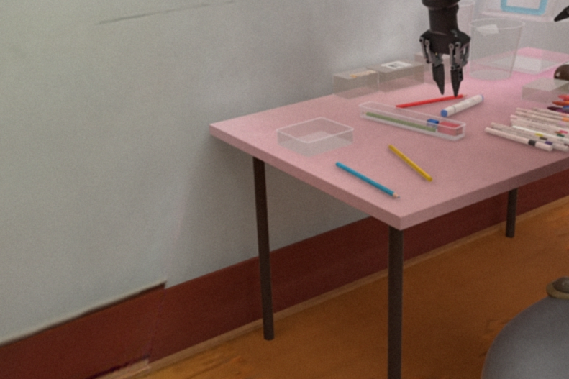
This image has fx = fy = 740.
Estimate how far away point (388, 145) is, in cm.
127.6
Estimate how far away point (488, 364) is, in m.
1.14
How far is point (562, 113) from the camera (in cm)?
135.2
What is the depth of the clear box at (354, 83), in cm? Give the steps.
Physical span ≈ 10.1 cm
Edges: (333, 88), (379, 78)
Span in the image = √((379 - 333)² + (88 - 78)²) = 47 px
Depth = focal length · physical span / span in the image = 740 · 10.1 / 47 = 159.0 cm
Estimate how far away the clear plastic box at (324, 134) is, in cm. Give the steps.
Physical span ≈ 13.0 cm
Edges: (280, 146), (351, 127)
Span in the image = √((351 - 280)² + (146 - 127)²) = 73 px
Depth = focal length · physical span / span in the image = 740 · 13.0 / 73 = 131.8 cm
